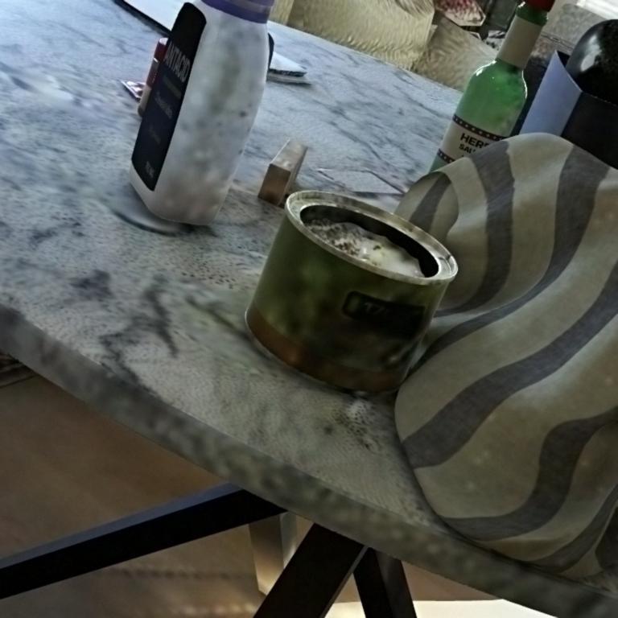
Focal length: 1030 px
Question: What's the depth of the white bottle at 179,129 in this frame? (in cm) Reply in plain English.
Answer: About 54.3cm from the camera.

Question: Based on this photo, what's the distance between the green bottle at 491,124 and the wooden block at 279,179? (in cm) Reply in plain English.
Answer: About 23.5cm apart.

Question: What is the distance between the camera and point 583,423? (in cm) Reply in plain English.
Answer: Its depth is about 39.4cm.

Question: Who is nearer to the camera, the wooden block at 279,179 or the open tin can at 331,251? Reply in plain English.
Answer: The open tin can.

